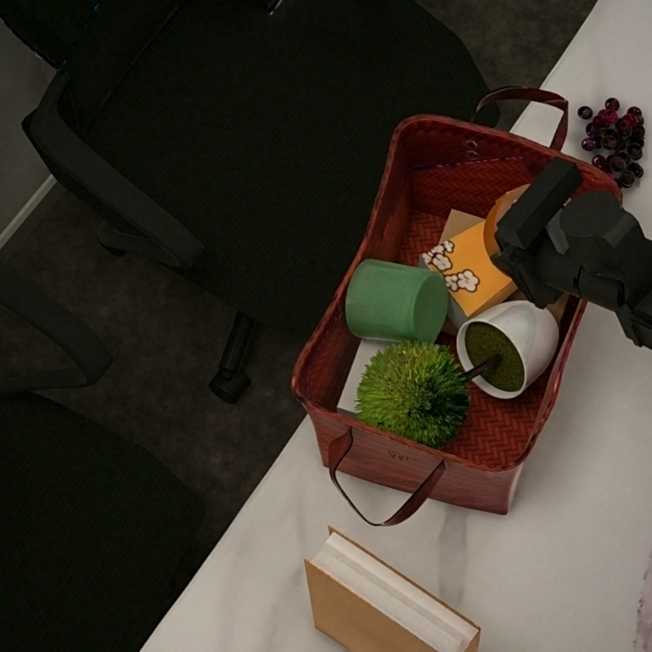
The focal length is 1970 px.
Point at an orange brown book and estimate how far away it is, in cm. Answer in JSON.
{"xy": [356, 594], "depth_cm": 179.5}
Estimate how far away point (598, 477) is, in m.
2.11
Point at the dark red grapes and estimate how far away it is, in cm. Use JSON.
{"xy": [607, 119], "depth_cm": 222.8}
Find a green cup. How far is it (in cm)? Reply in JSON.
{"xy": [379, 305], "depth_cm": 200.9}
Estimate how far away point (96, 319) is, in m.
2.97
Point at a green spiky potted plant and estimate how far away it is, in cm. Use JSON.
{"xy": [505, 347], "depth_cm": 204.3}
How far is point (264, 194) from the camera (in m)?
2.57
